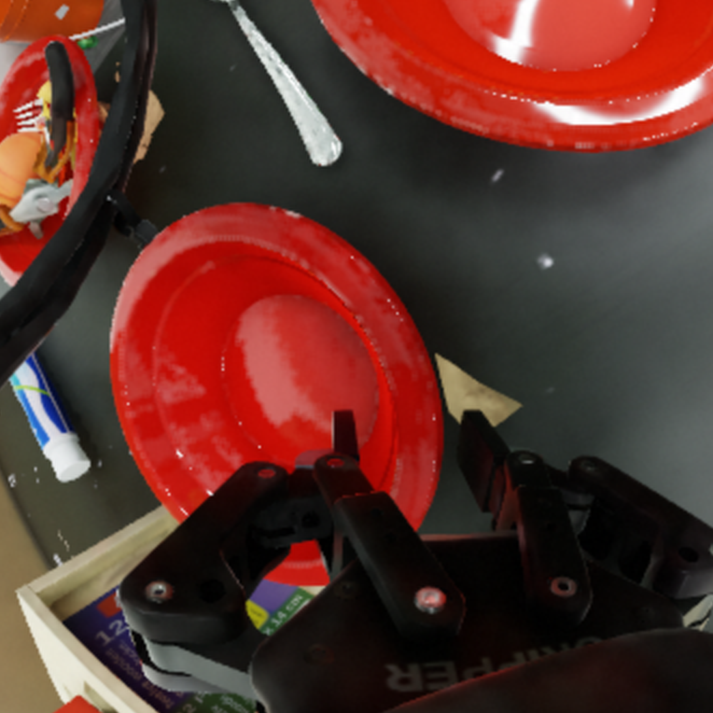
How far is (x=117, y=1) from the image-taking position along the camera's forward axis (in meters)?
1.104

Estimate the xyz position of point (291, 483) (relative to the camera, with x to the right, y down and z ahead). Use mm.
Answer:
(-17, 34, 120)

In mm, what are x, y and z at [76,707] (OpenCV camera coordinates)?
(-145, 191, 165)

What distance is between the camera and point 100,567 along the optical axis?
21.5 cm

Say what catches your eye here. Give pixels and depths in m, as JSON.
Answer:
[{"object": "silver utensil", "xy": [313, 134], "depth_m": 0.194}, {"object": "blue white toothpaste tube", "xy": [57, 418], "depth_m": 0.315}]

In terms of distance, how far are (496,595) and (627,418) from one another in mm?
127

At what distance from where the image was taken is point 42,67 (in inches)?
8.44

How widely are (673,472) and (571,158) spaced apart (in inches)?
5.36

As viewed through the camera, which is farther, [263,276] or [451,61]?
[263,276]

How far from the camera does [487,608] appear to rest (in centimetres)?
7.4

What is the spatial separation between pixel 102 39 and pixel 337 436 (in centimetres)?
175.0

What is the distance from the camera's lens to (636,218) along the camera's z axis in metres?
0.151

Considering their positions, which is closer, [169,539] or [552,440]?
[169,539]

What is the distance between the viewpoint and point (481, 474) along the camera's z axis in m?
0.144

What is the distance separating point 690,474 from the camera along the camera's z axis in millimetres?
161

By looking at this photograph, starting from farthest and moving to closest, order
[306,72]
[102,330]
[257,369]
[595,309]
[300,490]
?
1. [102,330]
2. [257,369]
3. [306,72]
4. [595,309]
5. [300,490]

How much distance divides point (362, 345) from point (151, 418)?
0.394 feet

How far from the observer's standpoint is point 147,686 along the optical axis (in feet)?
0.538
